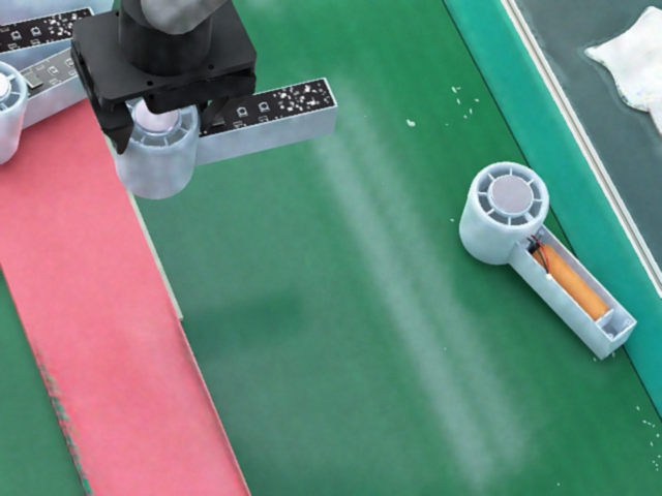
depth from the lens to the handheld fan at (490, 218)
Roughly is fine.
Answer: approximately 1.6 m
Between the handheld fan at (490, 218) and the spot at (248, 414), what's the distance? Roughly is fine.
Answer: approximately 0.2 m
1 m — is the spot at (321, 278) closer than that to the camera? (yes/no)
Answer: no
